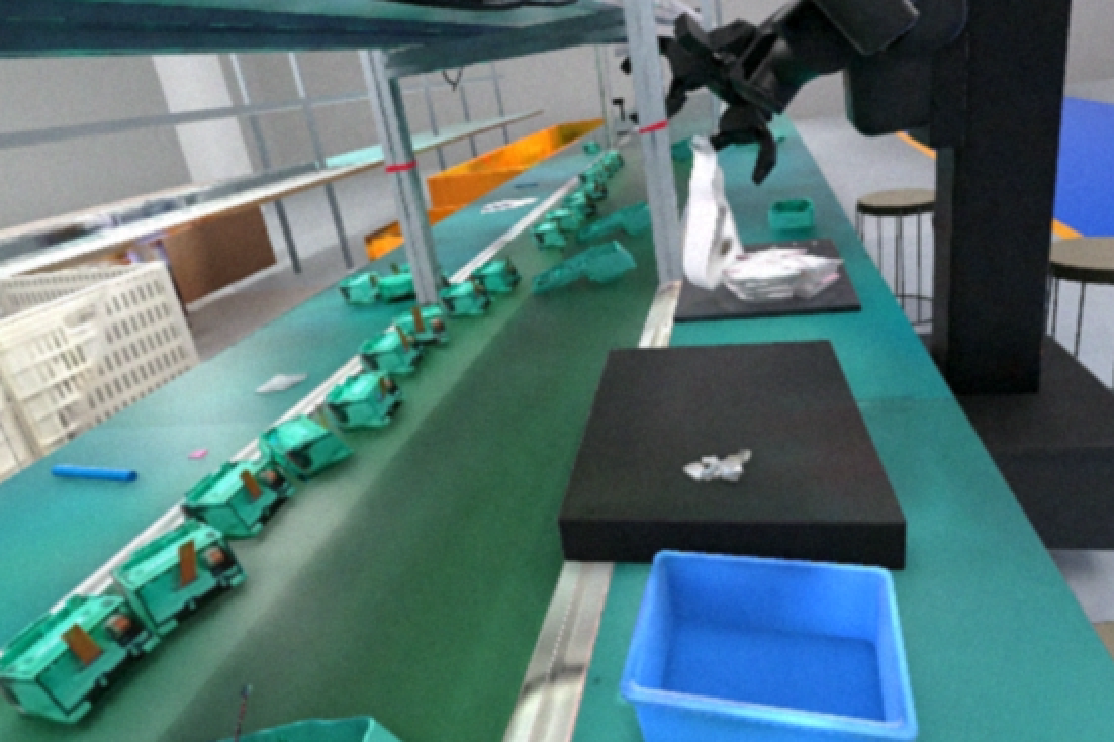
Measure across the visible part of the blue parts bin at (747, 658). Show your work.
True span ≈ 14.1 cm
Edge pixels: (627, 659), (909, 681)
Span in the image = sqrt((909 - 627)^2 + (681 - 659)^2) = 283 px
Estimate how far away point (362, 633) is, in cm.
51.2
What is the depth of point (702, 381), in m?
0.70
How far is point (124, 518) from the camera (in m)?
0.71
